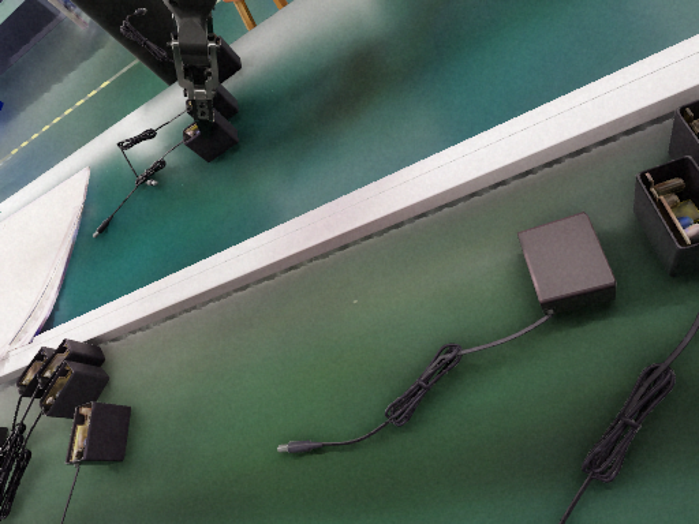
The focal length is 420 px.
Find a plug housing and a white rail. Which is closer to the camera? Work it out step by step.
Plug housing: at (552, 266), depth ≈ 24.5 cm
White rail: at (230, 269), depth ≈ 39.9 cm
Depths: 24.5 < 39.9
Answer: plug housing
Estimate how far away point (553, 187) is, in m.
0.29
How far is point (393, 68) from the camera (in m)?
0.42
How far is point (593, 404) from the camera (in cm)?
23.3
